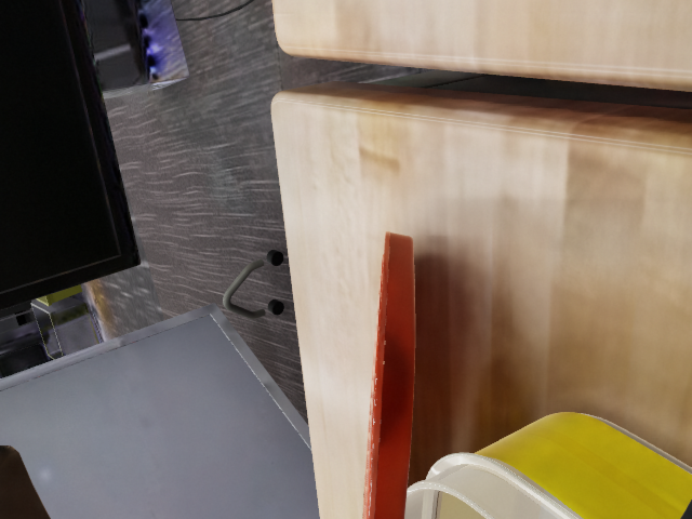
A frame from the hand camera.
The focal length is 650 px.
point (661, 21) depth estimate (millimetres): 167
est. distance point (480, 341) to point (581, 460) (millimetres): 76
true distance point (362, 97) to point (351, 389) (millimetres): 158
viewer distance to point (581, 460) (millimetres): 188
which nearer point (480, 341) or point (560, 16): point (560, 16)
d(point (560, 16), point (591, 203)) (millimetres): 56
